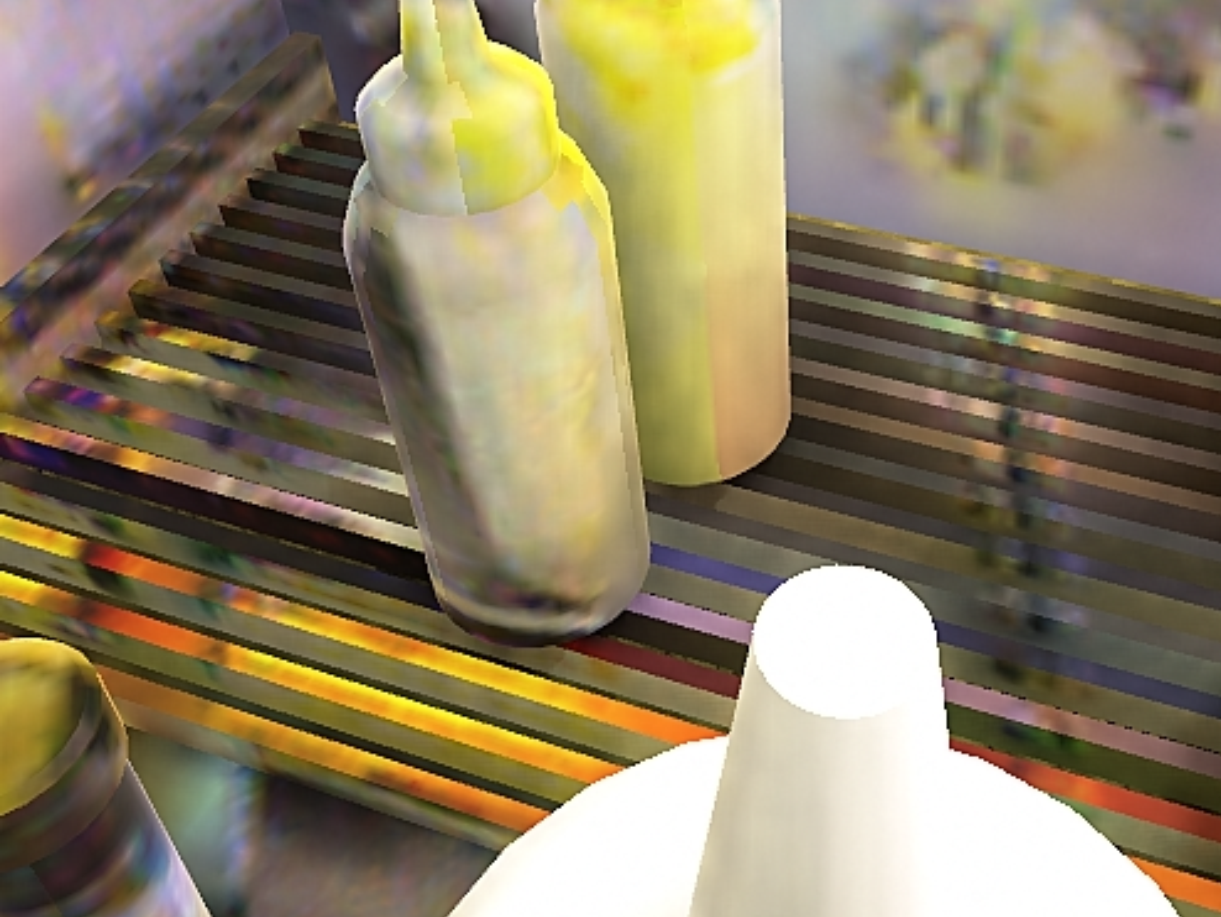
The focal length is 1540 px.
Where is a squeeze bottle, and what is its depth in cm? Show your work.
Position in the image: (502, 310)
Edges: (355, 291), (612, 224)
Span in pixels = √((612 − 355)² + (291 − 224)²) = 266 px
True span ≈ 5.0 cm
Depth = focal length × true span / span in pixels = 1540 × 5.0 / 266 = 28.9 cm
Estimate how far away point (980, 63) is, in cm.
59.5
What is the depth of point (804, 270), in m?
0.463
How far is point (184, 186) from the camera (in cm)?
47.3
